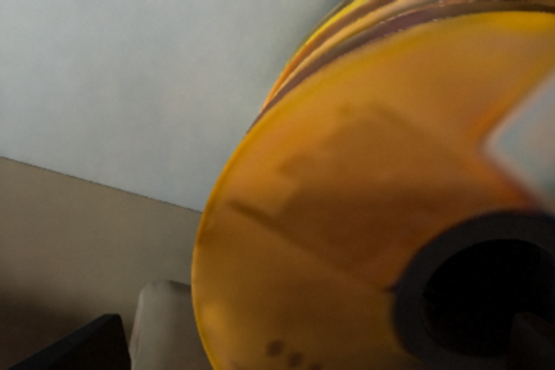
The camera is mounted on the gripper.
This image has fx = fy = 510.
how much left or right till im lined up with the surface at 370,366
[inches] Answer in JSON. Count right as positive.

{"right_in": 0.5}

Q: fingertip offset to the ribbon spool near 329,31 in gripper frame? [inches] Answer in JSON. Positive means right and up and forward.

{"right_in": 0.1, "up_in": 1.9, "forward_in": 2.3}

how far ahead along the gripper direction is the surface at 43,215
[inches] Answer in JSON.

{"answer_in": 2.9}

